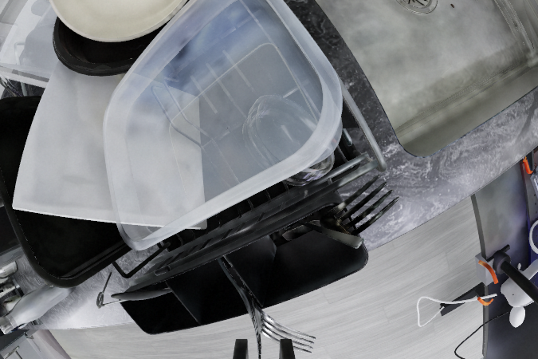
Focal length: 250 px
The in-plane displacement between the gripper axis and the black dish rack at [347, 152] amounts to 4.0 inches to the right and 5.6 inches up.
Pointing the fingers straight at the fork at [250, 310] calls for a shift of 0.4 inches to the left and 0.2 inches up.
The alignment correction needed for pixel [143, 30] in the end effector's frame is 4.2 inches to the left and 9.4 inches up.
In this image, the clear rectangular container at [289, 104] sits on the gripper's right.
